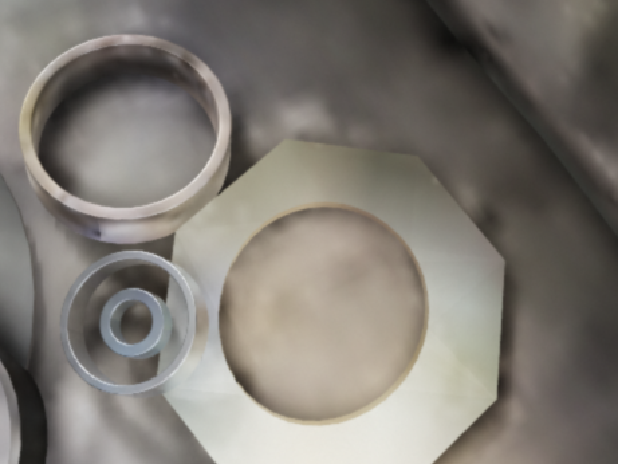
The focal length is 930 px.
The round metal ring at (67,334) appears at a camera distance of 23.3 centimetres.
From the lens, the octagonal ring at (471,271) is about 24.9 centimetres away.
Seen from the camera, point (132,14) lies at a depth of 26.8 centimetres.
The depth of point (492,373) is 24.2 centimetres.
